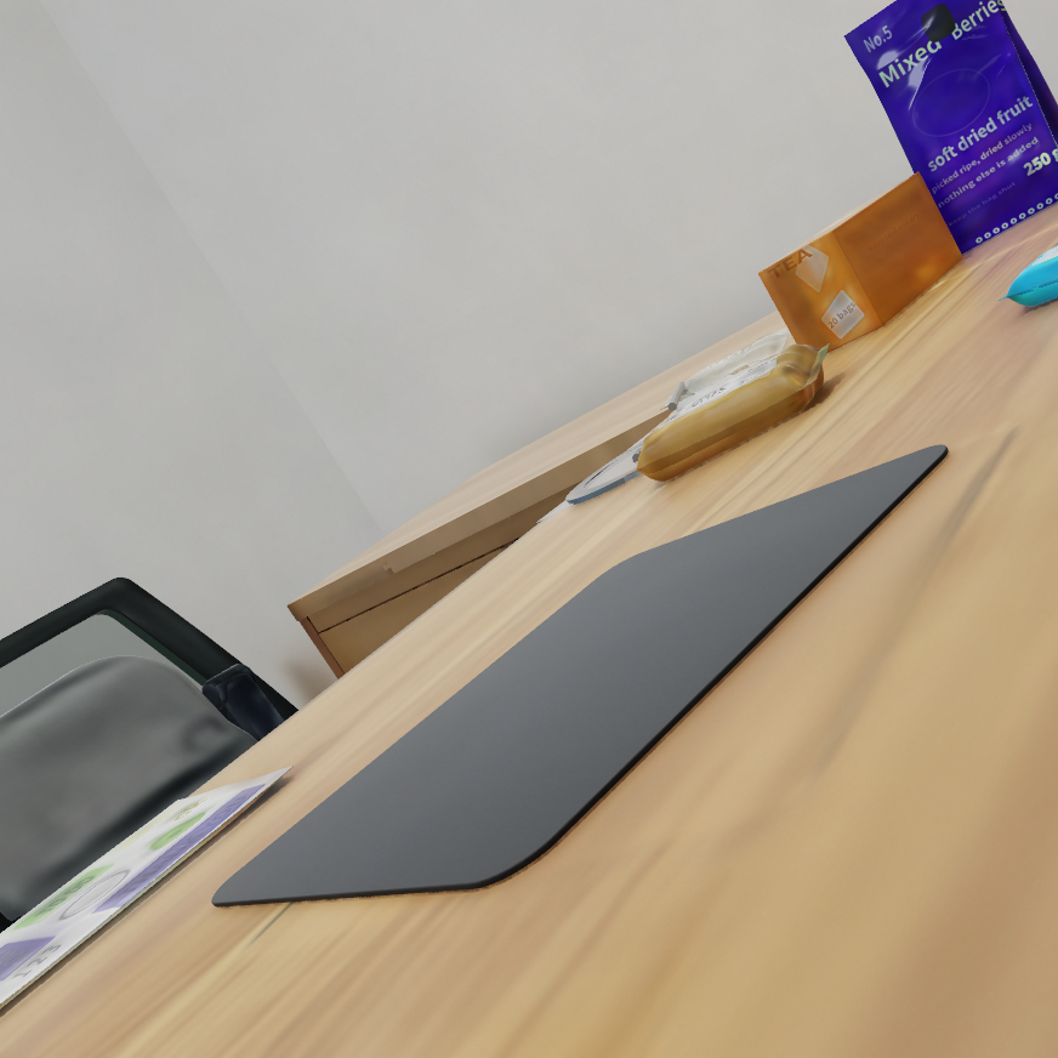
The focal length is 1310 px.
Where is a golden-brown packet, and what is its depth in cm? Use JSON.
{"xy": [738, 399], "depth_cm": 77.7}
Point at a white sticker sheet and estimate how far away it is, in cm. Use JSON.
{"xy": [203, 811], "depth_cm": 63.7}
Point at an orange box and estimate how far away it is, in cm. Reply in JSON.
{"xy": [834, 280], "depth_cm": 91.4}
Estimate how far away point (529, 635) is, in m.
0.599
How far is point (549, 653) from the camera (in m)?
0.541
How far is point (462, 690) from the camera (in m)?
0.569
